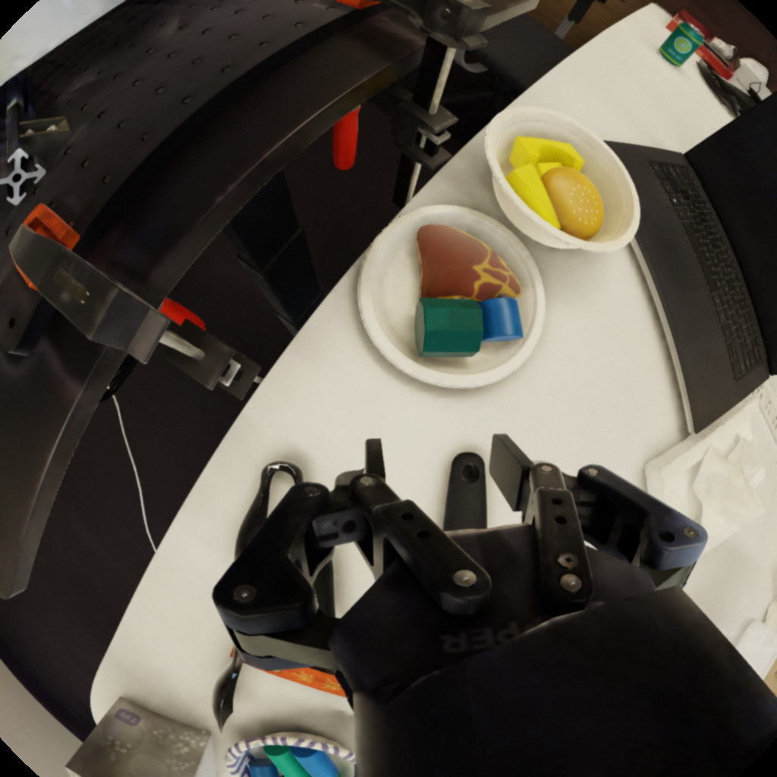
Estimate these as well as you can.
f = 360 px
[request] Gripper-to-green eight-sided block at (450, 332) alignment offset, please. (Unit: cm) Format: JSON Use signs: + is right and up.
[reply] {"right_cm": 2.3, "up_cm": 4.7}
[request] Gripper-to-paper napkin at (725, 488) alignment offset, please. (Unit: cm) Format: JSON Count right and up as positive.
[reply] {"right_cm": 35.2, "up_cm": -10.2}
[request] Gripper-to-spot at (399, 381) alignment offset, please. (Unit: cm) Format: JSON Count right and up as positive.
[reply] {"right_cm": -0.7, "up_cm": 0.7}
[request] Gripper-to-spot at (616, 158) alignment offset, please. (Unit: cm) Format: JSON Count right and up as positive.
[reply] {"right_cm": 20.1, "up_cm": 21.7}
